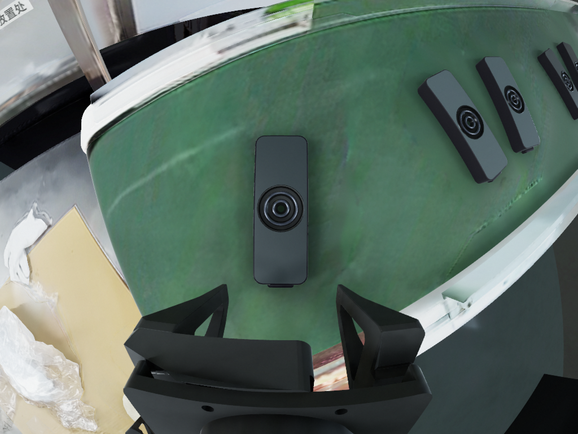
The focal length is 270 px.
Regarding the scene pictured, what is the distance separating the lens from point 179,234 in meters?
0.236

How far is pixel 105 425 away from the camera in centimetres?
34.7

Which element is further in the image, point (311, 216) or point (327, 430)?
point (311, 216)

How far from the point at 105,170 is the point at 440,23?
44.6cm

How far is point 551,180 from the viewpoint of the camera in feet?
0.797

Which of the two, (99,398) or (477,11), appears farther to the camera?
(99,398)

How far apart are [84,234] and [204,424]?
0.503 m

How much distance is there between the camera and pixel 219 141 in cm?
24.1

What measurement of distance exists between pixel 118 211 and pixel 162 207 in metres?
0.052

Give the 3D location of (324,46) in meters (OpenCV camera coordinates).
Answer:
(0.038, -0.183, 0.248)

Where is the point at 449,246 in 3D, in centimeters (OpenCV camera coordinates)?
(16.1, 2.9, 23.7)

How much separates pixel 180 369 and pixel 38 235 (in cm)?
54.8

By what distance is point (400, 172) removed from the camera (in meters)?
0.241

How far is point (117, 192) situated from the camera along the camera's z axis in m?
0.238

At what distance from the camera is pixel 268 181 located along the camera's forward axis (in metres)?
0.218

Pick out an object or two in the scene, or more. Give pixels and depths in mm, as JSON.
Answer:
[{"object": "white glove", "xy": [27, 238], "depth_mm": 364}]

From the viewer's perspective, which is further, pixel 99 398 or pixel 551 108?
pixel 99 398

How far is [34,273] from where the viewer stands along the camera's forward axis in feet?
1.205
